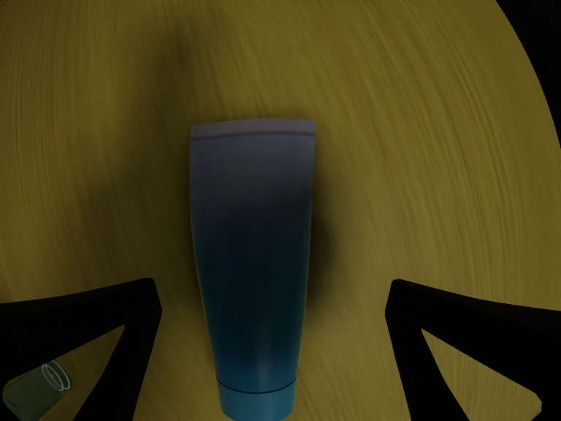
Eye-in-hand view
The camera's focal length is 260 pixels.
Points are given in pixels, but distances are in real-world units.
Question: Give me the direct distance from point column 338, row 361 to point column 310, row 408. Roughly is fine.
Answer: 4 cm

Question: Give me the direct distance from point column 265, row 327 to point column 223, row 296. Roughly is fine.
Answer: 2 cm

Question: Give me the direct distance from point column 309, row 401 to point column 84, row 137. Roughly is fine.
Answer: 19 cm

